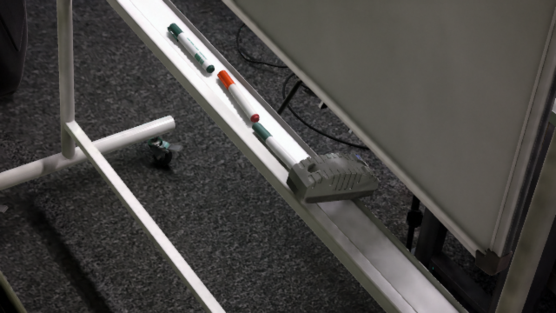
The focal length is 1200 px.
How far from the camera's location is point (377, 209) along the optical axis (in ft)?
9.367

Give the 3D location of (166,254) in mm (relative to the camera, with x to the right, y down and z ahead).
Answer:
(-224, 196, 2397)

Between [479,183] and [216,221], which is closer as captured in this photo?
[479,183]

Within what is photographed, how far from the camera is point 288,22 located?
5.765 feet

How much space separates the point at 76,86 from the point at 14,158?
31.0 centimetres

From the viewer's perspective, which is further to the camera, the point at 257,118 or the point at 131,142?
the point at 131,142

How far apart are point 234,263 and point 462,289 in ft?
1.667

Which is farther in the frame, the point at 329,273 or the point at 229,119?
the point at 329,273

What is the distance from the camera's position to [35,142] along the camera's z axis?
2917 mm

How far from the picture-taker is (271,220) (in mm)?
2795

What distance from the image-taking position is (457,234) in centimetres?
156.4

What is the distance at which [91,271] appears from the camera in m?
2.624

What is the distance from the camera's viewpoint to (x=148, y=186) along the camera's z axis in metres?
2.840

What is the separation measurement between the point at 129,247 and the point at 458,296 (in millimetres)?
739

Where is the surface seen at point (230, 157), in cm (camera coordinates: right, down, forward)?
(-11.7, 0.3, 294.3)

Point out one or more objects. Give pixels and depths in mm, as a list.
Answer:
- grey whiteboard eraser (315, 187): 1835 mm

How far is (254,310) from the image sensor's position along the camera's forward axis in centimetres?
258.6

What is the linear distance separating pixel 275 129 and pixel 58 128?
1.084 m
